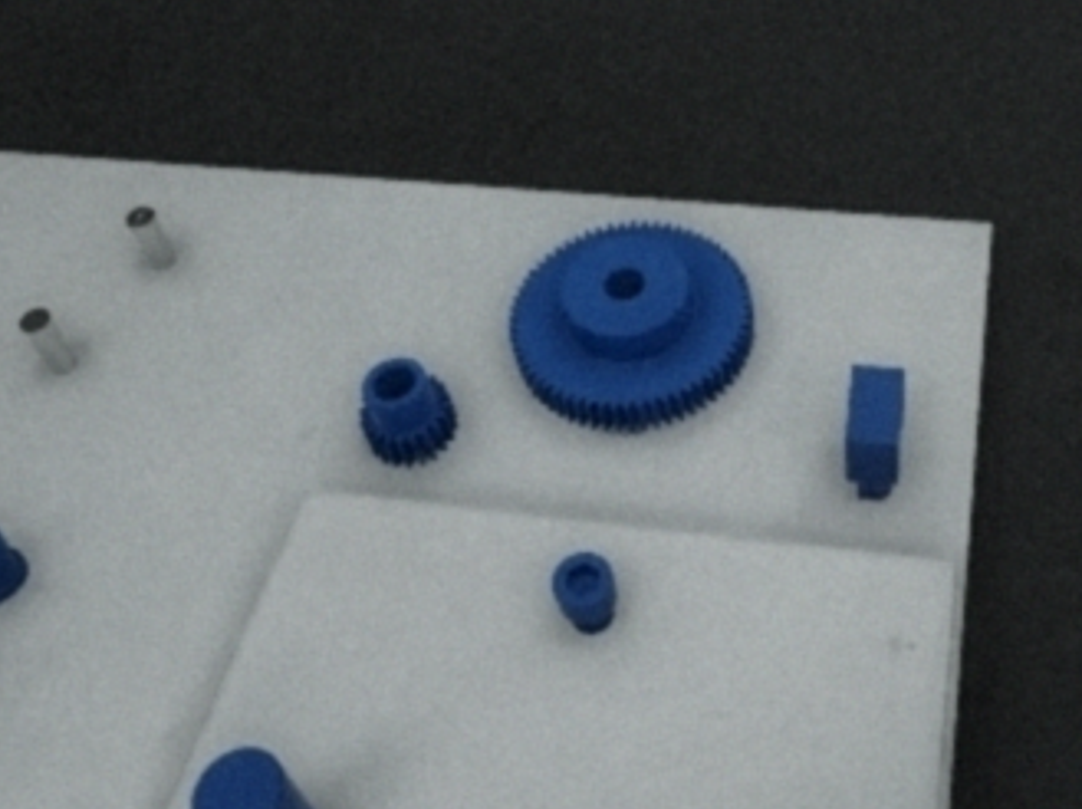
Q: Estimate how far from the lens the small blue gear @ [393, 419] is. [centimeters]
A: 34.5 centimeters
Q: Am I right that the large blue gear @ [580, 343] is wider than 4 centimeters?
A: Yes
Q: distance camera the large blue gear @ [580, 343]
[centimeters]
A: 36.2 centimeters
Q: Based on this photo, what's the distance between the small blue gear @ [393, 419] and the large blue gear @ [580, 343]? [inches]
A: 1.9 inches
